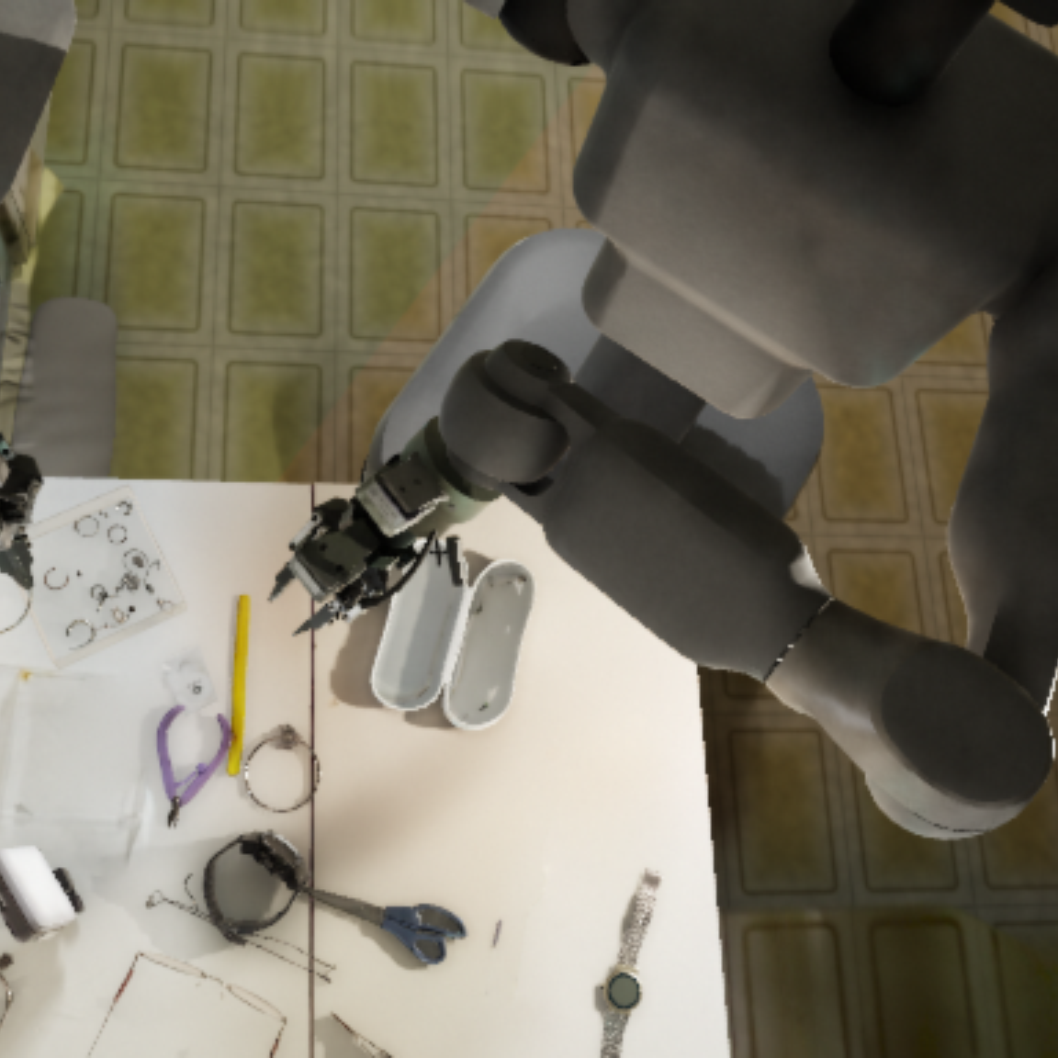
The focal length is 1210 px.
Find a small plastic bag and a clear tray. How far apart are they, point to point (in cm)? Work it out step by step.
Small plastic bag: pixel (180, 670), depth ≈ 107.0 cm
Clear tray: pixel (48, 602), depth ≈ 107.1 cm
Offset in the image plane ≈ 13.2 cm
Depth offset = 107.1 - 107.0 = 0.1 cm
Distance = sqrt(offset in the image plane^2 + depth offset^2) = sqrt(13.2^2 + 0.1^2) = 13.2 cm
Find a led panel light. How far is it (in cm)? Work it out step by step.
Position in the image: (26, 899)
Opposite edges: (8, 848), (57, 933)
Size in pixels = sqrt((57 - 8)^2 + (933 - 848)^2) = 98 px
True size ≈ 7.5 cm
Depth = focal length * true size / size in pixels = 1210 * 7.5 / 98 = 92.6 cm
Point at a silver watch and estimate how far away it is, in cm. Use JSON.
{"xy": [621, 982], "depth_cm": 103.9}
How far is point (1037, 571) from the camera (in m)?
0.735
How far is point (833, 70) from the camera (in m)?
0.769
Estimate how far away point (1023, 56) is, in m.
0.794
